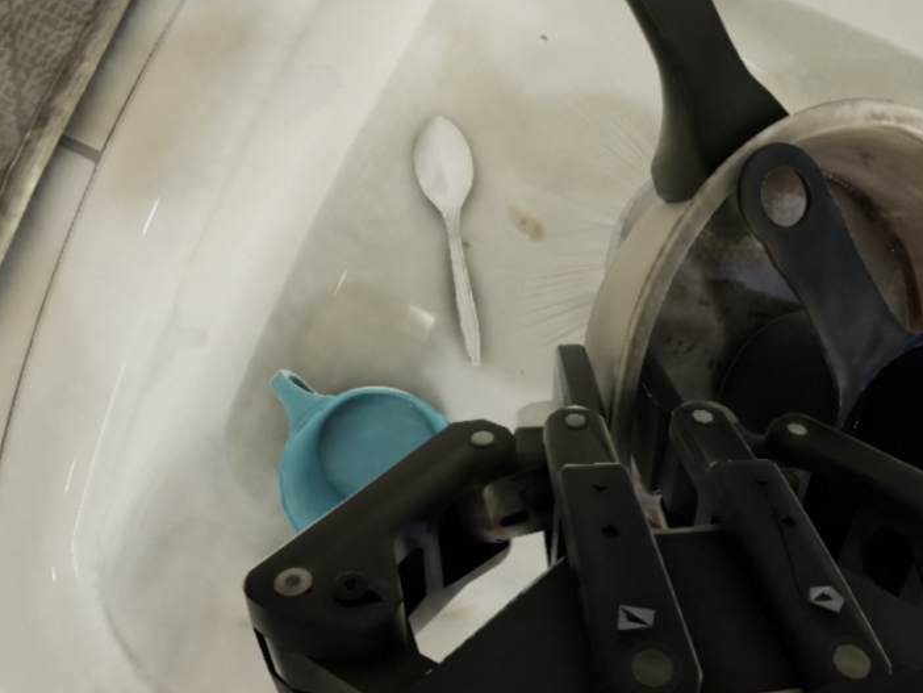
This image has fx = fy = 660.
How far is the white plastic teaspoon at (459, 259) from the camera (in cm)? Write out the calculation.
Actual size ≈ 14.2 cm
Edges: (435, 117), (477, 365)
Size in the image = √((477 - 435)² + (365 - 117)²) = 252 px
Distance from the camera = focal length · actual size / size in the image = 660 · 14.2 / 252 = 37.2 cm
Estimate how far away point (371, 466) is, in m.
0.38
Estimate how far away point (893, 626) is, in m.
0.08
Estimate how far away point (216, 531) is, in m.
0.30
